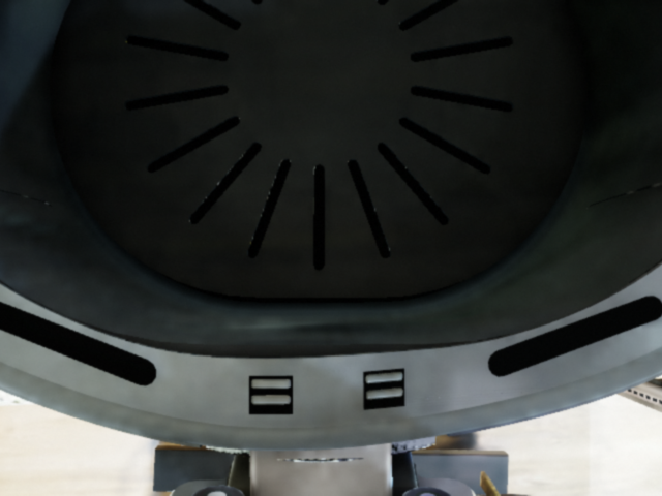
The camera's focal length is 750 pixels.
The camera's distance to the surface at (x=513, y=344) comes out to 6.2 inches.
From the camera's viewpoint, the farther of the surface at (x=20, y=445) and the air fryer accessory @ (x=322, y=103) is the surface at (x=20, y=445).
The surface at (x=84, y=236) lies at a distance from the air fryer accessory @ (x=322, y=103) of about 3.9 inches.
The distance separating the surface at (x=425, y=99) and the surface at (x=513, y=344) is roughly 5.8 inches.
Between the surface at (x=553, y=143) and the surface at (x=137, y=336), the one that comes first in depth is the surface at (x=137, y=336).
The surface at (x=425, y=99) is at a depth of 11.1 inches.
